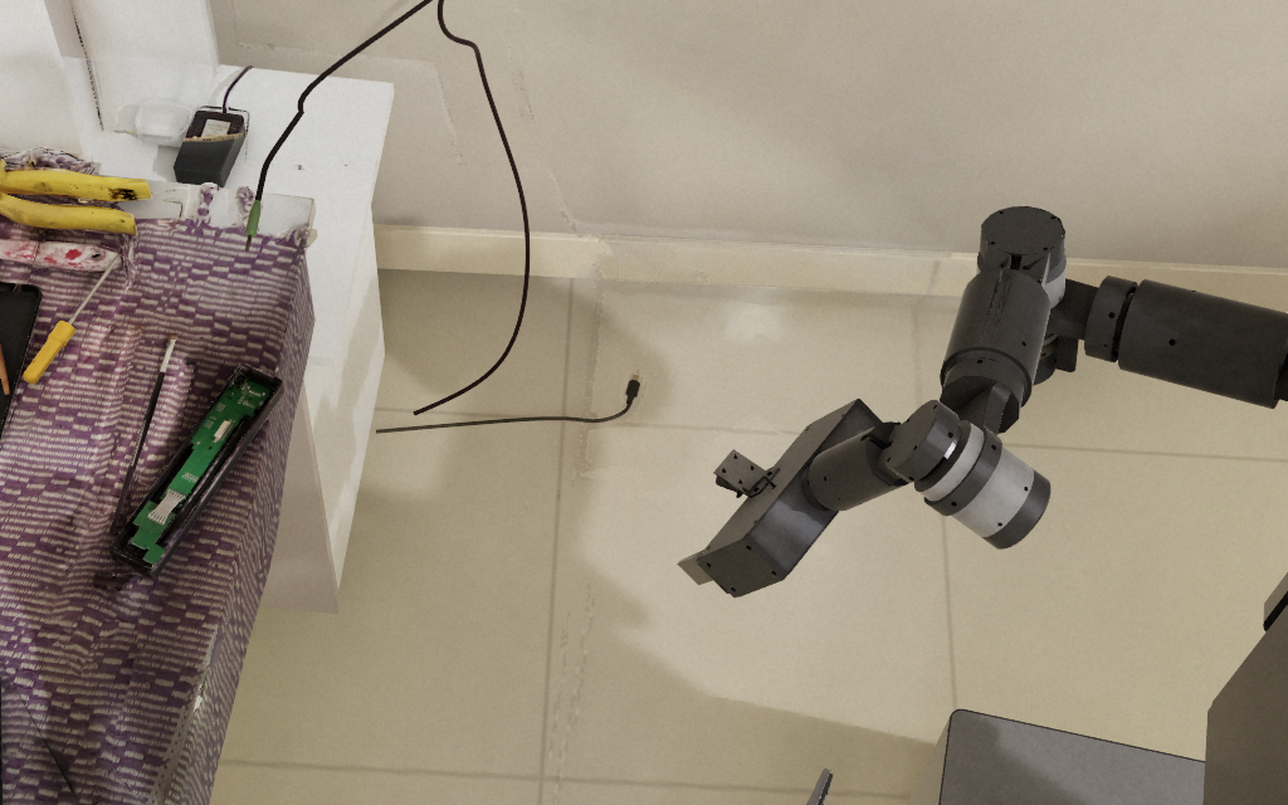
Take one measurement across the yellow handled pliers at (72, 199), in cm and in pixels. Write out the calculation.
Actual size: about 4.6 cm
Opposite edges: (68, 230), (76, 172)
Size in pixels = sqrt((76 - 68)^2 + (230 - 172)^2) = 59 px
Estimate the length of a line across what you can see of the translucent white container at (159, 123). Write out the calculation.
Actual size: about 5.0 cm
Opposite edges: (135, 121), (188, 127)
Size in pixels = sqrt((188 - 135)^2 + (127 - 121)^2) = 53 px
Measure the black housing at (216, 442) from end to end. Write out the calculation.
Actual size: about 18.1 cm
Opposite edges: (128, 568), (265, 372)
Size in pixels = sqrt((265 - 128)^2 + (568 - 372)^2) = 239 px
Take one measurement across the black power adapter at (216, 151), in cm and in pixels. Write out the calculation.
Actual size: about 5.3 cm
Opposite edges: (183, 138), (236, 159)
Size in pixels = sqrt((236 - 183)^2 + (159 - 138)^2) = 57 px
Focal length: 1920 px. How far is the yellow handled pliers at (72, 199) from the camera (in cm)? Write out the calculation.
Distance from the camera = focal length * actual size / size in pixels = 1920 * 4.6 / 59 = 149.7 cm
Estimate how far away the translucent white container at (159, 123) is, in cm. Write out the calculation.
Distance from the camera = focal length * actual size / size in pixels = 1920 * 5.0 / 53 = 181.1 cm
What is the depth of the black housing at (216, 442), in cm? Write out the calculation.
Distance from the camera = focal length * actual size / size in pixels = 1920 * 18.1 / 239 = 145.4 cm
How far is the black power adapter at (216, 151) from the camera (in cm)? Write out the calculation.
Distance from the camera = focal length * actual size / size in pixels = 1920 * 5.3 / 57 = 178.5 cm
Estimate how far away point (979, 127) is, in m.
2.153
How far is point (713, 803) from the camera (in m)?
2.034
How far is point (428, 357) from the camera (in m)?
2.313
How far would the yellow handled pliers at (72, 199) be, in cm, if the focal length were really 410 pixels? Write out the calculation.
Distance from the camera = focal length * actual size / size in pixels = 410 * 4.6 / 59 = 32.0 cm
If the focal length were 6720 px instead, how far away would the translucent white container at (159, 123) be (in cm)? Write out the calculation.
Distance from the camera = focal length * actual size / size in pixels = 6720 * 5.0 / 53 = 634.0 cm
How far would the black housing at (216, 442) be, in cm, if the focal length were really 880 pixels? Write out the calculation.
Distance from the camera = focal length * actual size / size in pixels = 880 * 18.1 / 239 = 66.6 cm
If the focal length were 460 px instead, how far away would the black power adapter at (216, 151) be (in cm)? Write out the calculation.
Distance from the camera = focal length * actual size / size in pixels = 460 * 5.3 / 57 = 42.8 cm
